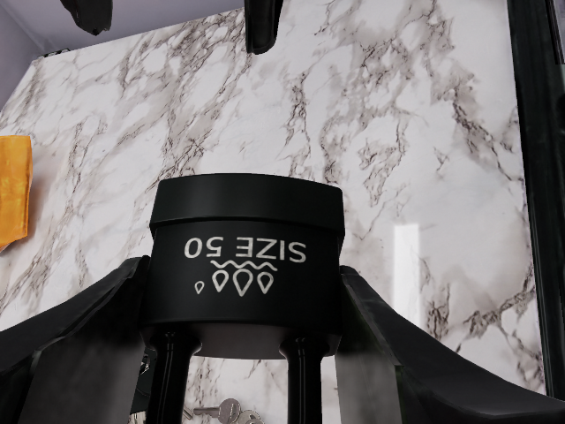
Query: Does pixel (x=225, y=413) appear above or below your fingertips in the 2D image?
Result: below
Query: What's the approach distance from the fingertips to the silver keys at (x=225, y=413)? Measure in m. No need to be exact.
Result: 0.03 m
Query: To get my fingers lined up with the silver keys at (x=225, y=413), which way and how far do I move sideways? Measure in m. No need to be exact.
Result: 0.03 m left
